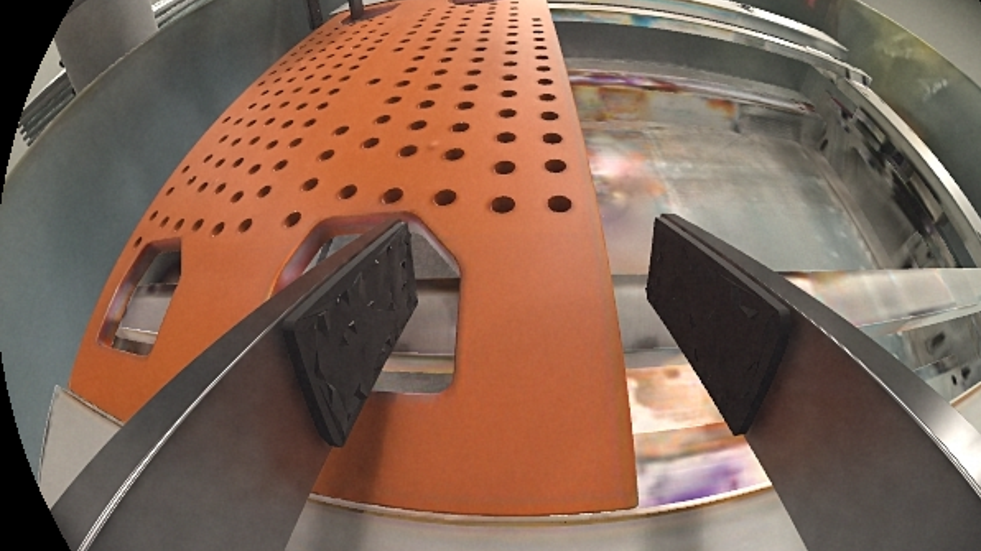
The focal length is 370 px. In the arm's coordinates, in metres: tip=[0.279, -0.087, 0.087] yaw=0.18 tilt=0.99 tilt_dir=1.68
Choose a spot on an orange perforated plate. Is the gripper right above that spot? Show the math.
Orange perforated plate: at (255, 189)
Going straight down, the gripper lands at: (529, 276)
Gap right in the image ≈ -0.114 m
Gap up in the image ≈ 0.048 m
Image right, in the arm's axes = (cos(yaw), sin(yaw)) = (cos(0.18), sin(0.18)) = (0.984, 0.179)
Image up, in the arm's axes = (-sin(yaw), cos(yaw)) = (-0.179, 0.984)
Move = gap right × image right + gap up × image up = -0.114 × (0.984, 0.179) + 0.048 × (-0.179, 0.984) = (-0.121, 0.027) m
Goal = tip + move = (0.279, -0.087) + (-0.121, 0.027) = (0.158, -0.060) m
Length of the move = √((-0.121)² + 0.027²) = 0.124 m
Lined up (within 0.02 m)? 0.124 ≥ 0.02, so no
